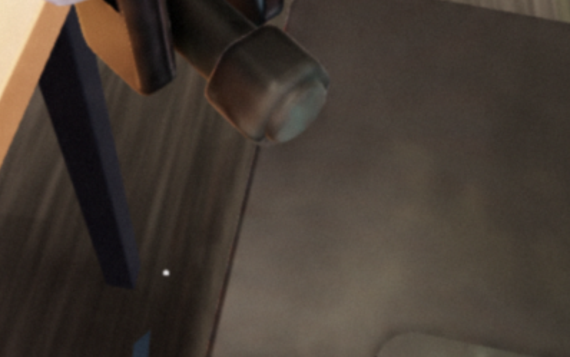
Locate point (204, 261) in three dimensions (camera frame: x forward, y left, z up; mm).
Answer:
(973, 116, -118)

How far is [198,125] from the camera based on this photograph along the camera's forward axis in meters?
1.09

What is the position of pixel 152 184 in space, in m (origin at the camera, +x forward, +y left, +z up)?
(1.030, 0.201, -0.009)

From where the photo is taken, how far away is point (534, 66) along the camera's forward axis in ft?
0.87

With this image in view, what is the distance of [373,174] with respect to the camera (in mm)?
233

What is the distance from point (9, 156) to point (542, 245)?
954 mm

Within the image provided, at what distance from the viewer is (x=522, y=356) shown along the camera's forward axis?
0.628ft

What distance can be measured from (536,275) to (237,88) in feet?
0.46

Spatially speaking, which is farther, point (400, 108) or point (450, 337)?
point (400, 108)

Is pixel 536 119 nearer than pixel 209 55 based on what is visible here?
No

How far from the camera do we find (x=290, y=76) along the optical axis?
0.384 ft

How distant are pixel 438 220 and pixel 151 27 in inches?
5.45

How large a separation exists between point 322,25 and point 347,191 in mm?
75

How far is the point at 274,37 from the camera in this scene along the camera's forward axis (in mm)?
121

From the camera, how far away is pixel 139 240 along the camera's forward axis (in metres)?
0.98

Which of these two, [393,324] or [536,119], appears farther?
[536,119]

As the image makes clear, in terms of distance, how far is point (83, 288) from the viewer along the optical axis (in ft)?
3.07
